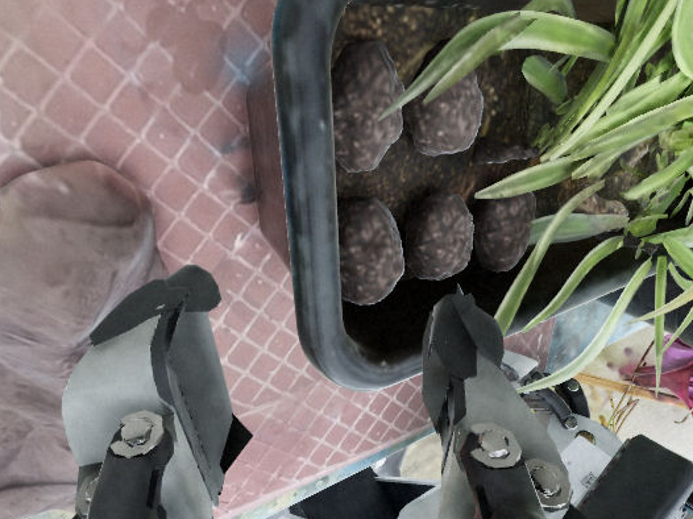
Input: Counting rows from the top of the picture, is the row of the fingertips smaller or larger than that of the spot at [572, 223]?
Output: Larger.
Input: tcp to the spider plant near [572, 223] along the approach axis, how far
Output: Approximately 0.134 metres.
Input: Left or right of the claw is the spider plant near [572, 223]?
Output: Right.
